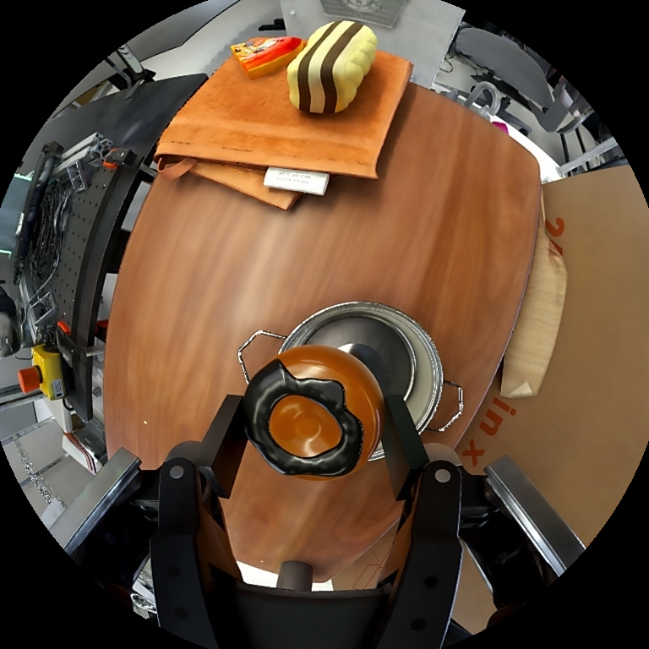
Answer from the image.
how far should the hand go to the side and up or down to be in front of the orange towel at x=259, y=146
Give it in cm. Just the number. Positive means right and up.
Answer:
[-3.9, +13.6]
how far should the hand go to the side and up or down to be in front of the yellow striped toy at x=323, y=89
Give it in cm. Just the number. Positive means right and up.
Answer:
[+0.4, +16.2]
how far should the hand go to the side and up or down to be in front of the yellow stop box at x=62, y=388
Give it in cm. Just the number. Positive means right and up.
Answer:
[-41.5, -9.9]
How far in front of the tool tip does the orange towel sit along the tool axis, ignoring sideways offset? Give it in cm. Just the number.
Answer:
8.0
